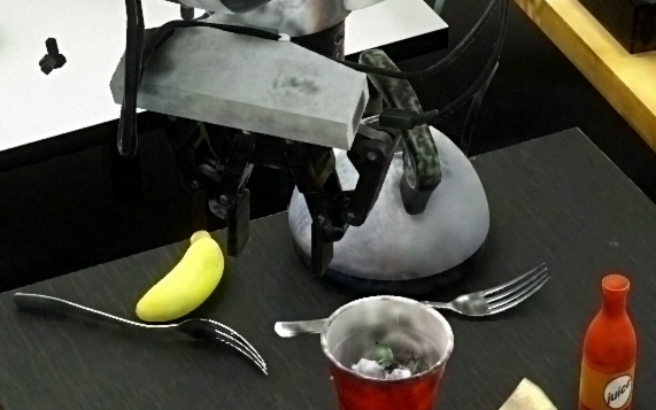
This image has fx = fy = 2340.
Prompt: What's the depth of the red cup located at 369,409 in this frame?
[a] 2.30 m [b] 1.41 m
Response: [b]

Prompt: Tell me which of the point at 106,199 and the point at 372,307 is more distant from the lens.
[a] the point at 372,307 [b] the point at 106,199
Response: [b]

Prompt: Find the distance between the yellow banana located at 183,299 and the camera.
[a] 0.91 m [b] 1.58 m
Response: [b]

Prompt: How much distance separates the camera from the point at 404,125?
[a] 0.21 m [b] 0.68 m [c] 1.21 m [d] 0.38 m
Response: [c]

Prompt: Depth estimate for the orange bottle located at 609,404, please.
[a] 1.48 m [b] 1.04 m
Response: [a]

